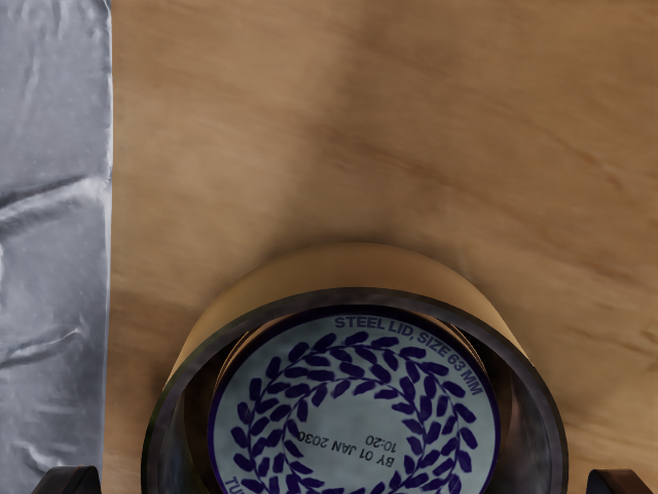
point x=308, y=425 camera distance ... 0.124 meters
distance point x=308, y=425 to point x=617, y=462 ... 0.076 meters
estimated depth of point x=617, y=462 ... 0.135 meters
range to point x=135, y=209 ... 0.120 meters
